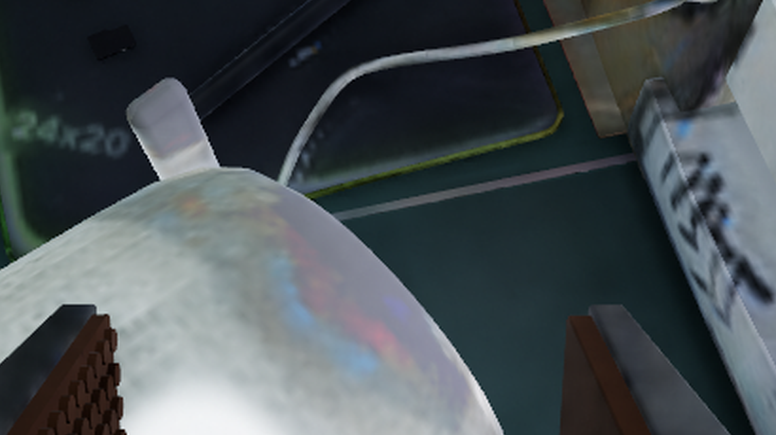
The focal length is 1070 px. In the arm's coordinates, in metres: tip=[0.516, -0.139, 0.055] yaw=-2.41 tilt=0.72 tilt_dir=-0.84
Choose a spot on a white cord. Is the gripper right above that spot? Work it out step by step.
White cord: at (546, 36)
Where the gripper would land: (347, 394)
Gap right in the image ≈ 0.053 m
Gap up in the image ≈ 0.142 m
Image right, in the arm's axes = (cos(yaw), sin(yaw)) = (cos(-2.41), sin(-2.41)) = (-0.744, -0.668)
Image up, in the arm's axes = (-sin(yaw), cos(yaw)) = (0.668, -0.744)
Move = gap right · image right + gap up · image up = 0.053 · (-0.744, -0.668) + 0.142 · (0.668, -0.744) = (0.055, -0.141) m
New position = tip + move = (0.516, -0.139) + (0.055, -0.141) = (0.571, -0.280) m
Length of the move = √(0.055² + (-0.141)²) = 0.151 m
Lined up (within 0.02 m)? 0.151 ≥ 0.02, so no
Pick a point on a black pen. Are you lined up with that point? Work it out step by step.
Black pen: at (205, 103)
Where the gripper would land: (347, 394)
Gap right in the image ≈ -0.055 m
Gap up in the image ≈ 0.148 m
Image right, in the arm's axes = (cos(yaw), sin(yaw)) = (cos(-2.41), sin(-2.41)) = (-0.744, -0.668)
Image up, in the arm's axes = (-sin(yaw), cos(yaw)) = (0.668, -0.744)
Move = gap right · image right + gap up · image up = -0.055 · (-0.744, -0.668) + 0.148 · (0.668, -0.744) = (0.140, -0.073) m
New position = tip + move = (0.516, -0.139) + (0.140, -0.073) = (0.656, -0.212) m
Length of the move = √(0.140² + (-0.073)²) = 0.158 m
Lined up (within 0.02 m)? 0.158 ≥ 0.02, so no
